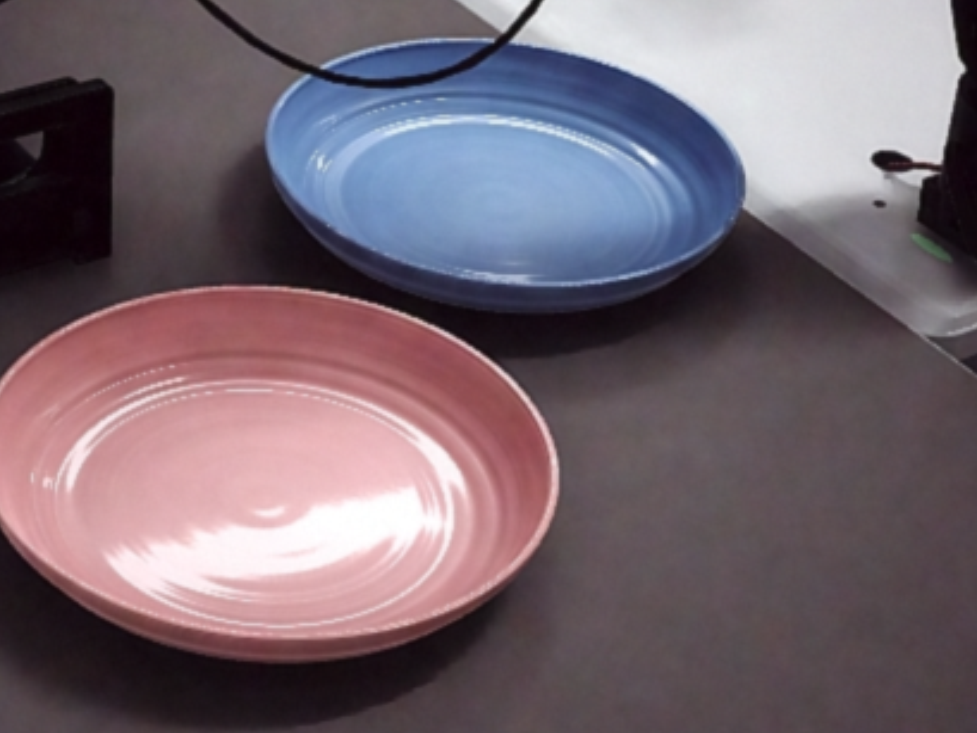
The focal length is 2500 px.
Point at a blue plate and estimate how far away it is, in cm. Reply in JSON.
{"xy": [507, 134], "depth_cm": 108.5}
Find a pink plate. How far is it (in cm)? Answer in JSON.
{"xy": [249, 466], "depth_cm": 88.3}
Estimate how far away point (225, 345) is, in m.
0.931
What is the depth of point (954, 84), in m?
1.149
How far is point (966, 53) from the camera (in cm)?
96.3
